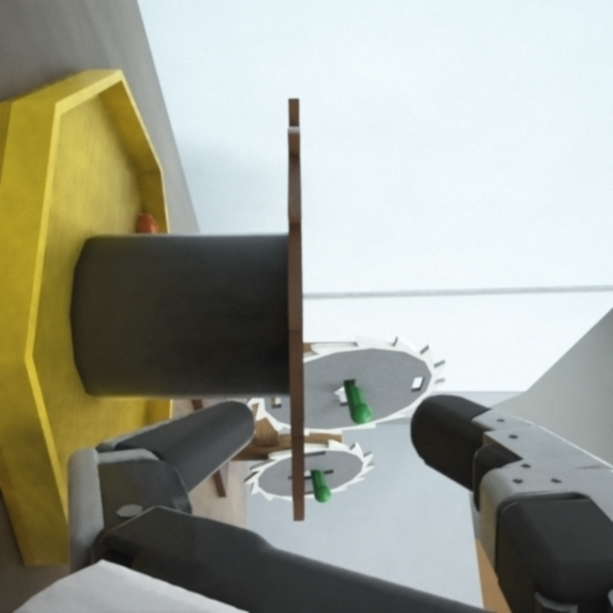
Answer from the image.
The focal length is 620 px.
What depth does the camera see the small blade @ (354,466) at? Depth: 61.4 cm.
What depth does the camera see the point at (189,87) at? Depth: 39.5 cm.
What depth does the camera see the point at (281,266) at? Depth: 21.8 cm.
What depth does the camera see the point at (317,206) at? Depth: 51.4 cm.
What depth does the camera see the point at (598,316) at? Depth: 72.4 cm.
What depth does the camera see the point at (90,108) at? Depth: 23.6 cm.
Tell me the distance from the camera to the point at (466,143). The depth is 44.7 cm.
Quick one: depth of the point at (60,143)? Somewhere near 20.6 cm.
